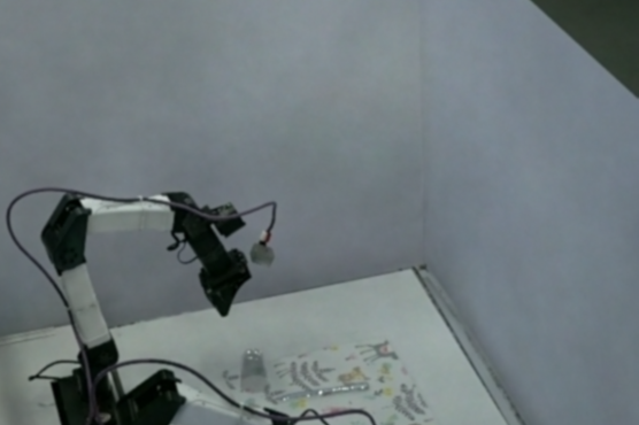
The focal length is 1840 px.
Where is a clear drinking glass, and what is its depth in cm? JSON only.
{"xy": [254, 373], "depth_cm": 371.7}
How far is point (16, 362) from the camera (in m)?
3.906
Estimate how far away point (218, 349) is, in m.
3.881
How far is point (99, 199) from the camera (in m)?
3.526
